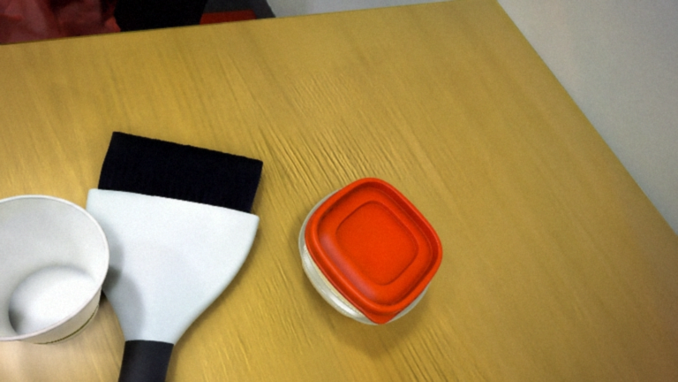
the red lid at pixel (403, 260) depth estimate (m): 0.39
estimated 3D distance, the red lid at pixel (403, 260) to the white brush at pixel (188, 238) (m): 0.19
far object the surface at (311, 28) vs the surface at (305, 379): surface at (311, 28)
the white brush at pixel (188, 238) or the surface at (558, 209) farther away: surface at (558, 209)
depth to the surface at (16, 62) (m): 0.43
